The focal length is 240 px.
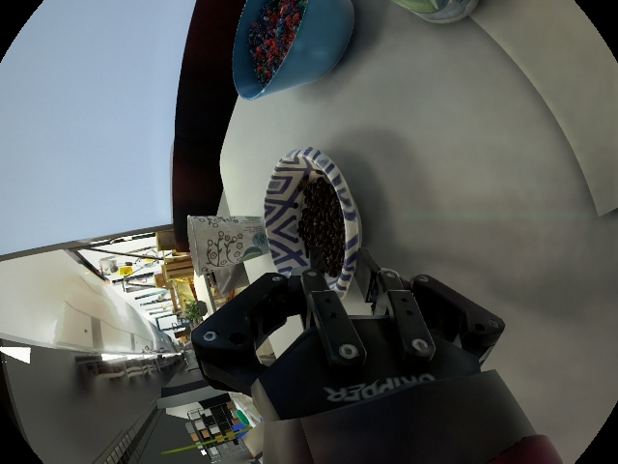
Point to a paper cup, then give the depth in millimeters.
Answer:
(226,249), 303 millimeters

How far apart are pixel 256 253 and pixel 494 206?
0.975 ft

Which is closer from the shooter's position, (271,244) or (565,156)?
(565,156)

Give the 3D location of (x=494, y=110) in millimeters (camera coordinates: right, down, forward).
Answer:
(106, -69, 97)

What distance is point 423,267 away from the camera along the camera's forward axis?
157 millimetres

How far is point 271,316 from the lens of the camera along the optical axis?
0.12m

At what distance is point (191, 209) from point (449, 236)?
172.2 centimetres

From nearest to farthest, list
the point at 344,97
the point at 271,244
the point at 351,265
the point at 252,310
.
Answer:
1. the point at 252,310
2. the point at 351,265
3. the point at 344,97
4. the point at 271,244

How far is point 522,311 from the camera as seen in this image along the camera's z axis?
97 millimetres

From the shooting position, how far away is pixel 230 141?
0.47 m

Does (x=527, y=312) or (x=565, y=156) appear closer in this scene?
(x=565, y=156)

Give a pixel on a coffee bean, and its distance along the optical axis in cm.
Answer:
[319, 226], 24.6 cm

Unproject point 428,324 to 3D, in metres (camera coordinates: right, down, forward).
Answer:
(0.067, 0.051, 0.118)

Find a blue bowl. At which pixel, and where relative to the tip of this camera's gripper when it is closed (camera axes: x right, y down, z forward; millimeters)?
[319, 21], offset (-12, -173, -41)

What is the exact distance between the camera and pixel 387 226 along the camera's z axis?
18.0 cm

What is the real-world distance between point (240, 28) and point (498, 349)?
1.329 ft

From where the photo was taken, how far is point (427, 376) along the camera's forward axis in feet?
0.21

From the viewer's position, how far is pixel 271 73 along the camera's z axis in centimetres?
21.1

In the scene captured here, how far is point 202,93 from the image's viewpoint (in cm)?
83.8

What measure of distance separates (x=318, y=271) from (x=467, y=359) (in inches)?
3.30
